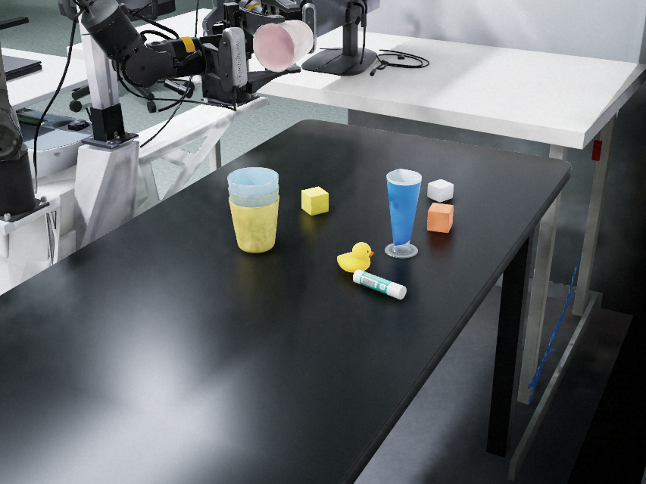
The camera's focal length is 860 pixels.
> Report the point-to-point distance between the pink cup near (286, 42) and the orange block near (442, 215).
About 0.38 m
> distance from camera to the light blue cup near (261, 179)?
About 1.33 m
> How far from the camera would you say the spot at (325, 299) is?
About 1.20 m
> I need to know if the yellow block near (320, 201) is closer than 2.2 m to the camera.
Yes
